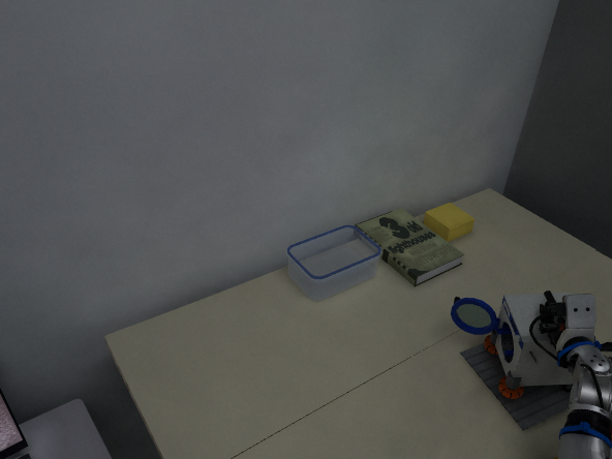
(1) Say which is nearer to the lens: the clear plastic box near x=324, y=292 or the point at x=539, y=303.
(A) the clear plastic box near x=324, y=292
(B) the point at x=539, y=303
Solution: B
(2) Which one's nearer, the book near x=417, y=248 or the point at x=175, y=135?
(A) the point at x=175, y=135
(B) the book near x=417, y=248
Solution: A
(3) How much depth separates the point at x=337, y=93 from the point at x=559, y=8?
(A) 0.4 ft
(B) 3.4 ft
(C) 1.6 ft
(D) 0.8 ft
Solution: D
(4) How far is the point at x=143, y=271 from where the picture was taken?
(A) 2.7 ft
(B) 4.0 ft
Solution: B
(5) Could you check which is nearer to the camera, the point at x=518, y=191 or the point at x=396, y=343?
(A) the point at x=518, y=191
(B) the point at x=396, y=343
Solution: B
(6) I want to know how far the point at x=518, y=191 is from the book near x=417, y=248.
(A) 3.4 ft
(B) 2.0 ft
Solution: B
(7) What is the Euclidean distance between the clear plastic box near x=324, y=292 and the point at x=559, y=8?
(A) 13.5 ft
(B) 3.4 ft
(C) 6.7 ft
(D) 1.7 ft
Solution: B
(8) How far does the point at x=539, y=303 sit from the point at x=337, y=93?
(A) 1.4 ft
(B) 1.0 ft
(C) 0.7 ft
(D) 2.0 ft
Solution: D
